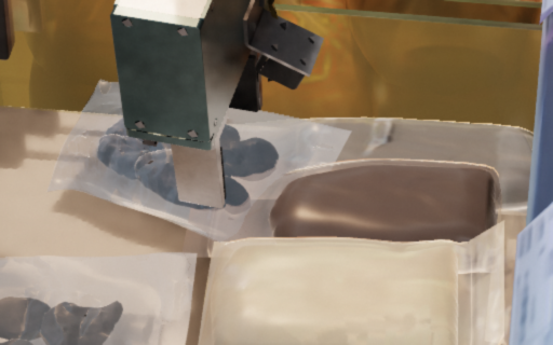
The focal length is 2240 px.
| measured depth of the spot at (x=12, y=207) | 120.4 centimetres |
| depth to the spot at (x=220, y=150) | 114.6 centimetres |
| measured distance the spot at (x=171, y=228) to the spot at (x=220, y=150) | 6.7 centimetres |
